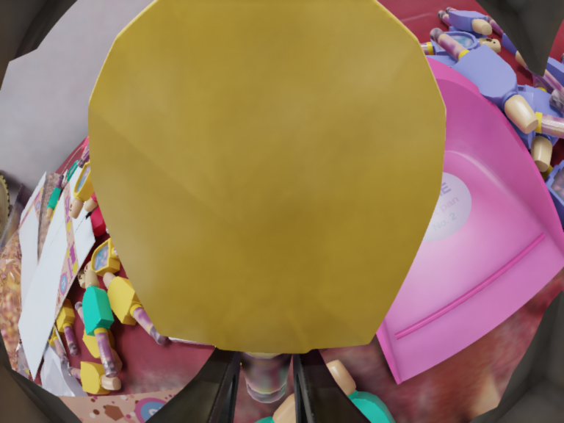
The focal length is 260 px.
**Question:** depth from camera for the teal toy seen at column 95, row 305
(Unit: millimeters) Format: JSON
**Answer:** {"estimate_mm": 299}

**Question:** In this picture, how far from the camera is the spot at column 478, row 375 in millimeters? Format: JSON
**Answer:** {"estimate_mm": 151}

**Question:** Compute the depth of the flat white packaging seen at column 26, row 219 in camera coordinates. (Unit: millimeters) Format: JSON
**Answer:** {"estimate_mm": 664}

**Question:** Estimate depth: the periwinkle toy seen at column 479, row 26. (Unit: millimeters) Format: JSON
**Answer:** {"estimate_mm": 222}

**Question:** At what distance from the camera does the spot at column 51, row 184 appear in millimeters? Format: JSON
**Answer:** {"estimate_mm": 698}

